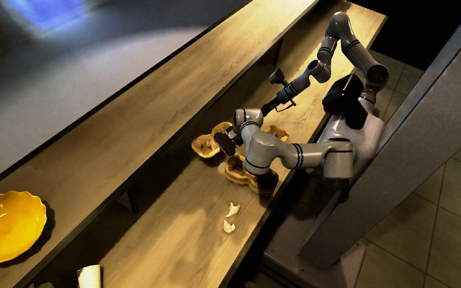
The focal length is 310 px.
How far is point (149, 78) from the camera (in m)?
1.228
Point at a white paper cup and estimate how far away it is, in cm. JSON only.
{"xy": [86, 279], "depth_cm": 95.9}
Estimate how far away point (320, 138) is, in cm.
107.5
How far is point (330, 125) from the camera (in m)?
1.060
